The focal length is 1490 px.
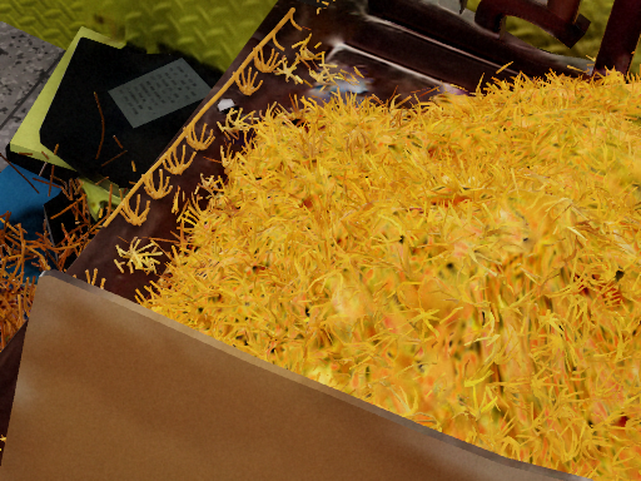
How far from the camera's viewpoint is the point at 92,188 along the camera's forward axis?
5.081ft

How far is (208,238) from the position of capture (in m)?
1.103

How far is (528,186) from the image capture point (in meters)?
0.934

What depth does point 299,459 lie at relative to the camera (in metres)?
0.625

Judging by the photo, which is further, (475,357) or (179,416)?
(475,357)

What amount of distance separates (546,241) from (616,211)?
9.7cm

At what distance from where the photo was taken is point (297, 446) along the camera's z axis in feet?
2.036

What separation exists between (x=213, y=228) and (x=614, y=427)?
13.42 inches

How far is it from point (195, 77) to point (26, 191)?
223 millimetres

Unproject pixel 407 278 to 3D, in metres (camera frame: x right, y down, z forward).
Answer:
(0.053, 0.023, 0.906)

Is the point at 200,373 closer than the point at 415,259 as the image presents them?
Yes

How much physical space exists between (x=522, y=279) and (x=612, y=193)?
0.155m

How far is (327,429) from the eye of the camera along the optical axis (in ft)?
1.984

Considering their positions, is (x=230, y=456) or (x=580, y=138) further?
(x=580, y=138)

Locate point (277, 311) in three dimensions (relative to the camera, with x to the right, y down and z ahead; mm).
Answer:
(-28, 46, 973)

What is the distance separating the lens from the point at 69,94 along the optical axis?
160.7cm

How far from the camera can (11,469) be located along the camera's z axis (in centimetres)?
72.6
